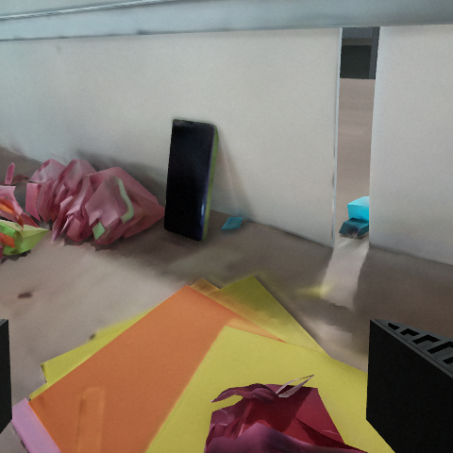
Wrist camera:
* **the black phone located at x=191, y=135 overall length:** 15.7cm
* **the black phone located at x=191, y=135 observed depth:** 54.4cm
